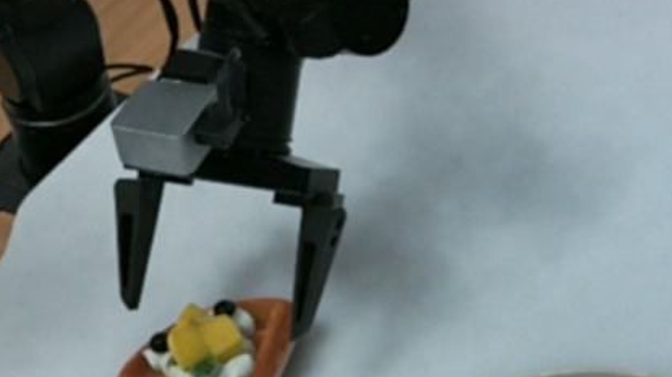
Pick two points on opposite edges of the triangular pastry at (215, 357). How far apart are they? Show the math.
Actual span ≈ 7.9 cm
Endpoints: (142, 346), (283, 369)
Span in the image = √((283 - 142)² + (369 - 346)²) = 143 px
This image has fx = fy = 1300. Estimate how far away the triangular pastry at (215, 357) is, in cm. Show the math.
Depth = focal length · actual span / span in the image = 1300 · 7.9 / 143 = 71.8 cm
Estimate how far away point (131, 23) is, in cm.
216.4
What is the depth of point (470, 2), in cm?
100.3
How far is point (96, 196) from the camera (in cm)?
87.0
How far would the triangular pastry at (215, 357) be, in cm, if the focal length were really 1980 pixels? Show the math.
Depth = focal length · actual span / span in the image = 1980 · 7.9 / 143 = 109.4 cm
